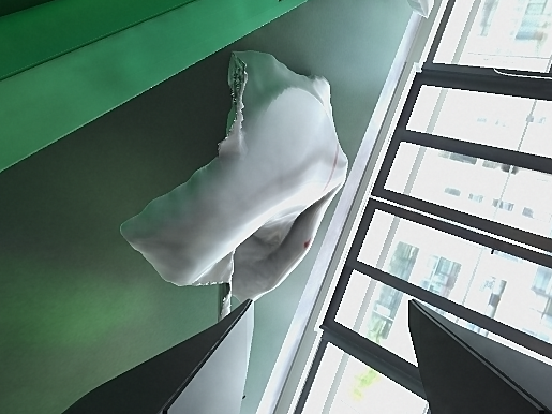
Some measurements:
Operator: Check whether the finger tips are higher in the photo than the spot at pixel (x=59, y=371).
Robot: Yes.
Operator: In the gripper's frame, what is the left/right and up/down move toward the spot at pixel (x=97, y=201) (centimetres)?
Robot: Shift 14.6 cm to the left and 4.8 cm up.
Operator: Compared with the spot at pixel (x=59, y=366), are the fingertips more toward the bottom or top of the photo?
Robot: The fingertips are nearer the top of the photo than the spot at pixel (x=59, y=366).
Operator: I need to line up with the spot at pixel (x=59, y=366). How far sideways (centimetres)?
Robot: Roughly 18.0 cm to the left.
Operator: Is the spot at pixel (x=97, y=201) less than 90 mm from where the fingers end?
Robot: no
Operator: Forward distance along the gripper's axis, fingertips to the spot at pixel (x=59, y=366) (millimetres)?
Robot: Looks like 82 mm.
